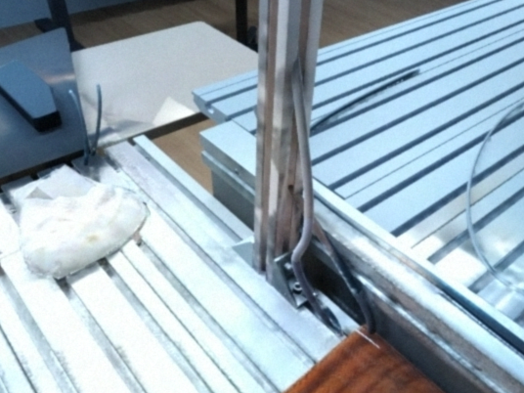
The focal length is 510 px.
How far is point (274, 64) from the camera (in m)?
0.35
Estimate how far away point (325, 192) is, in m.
0.47
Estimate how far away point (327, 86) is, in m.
0.63
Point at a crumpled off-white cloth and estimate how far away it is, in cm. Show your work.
Location: (51, 221)
Edges: (18, 245), (126, 188)
Apparent size = √((126 − 18)² + (245 − 188)²) = 122 px
Physical size ≈ 11.9 cm
Depth = focal length × physical size ÷ apparent size = 510 × 11.9 ÷ 122 = 49.7 cm
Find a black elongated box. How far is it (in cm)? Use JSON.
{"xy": [14, 88], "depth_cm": 67.6}
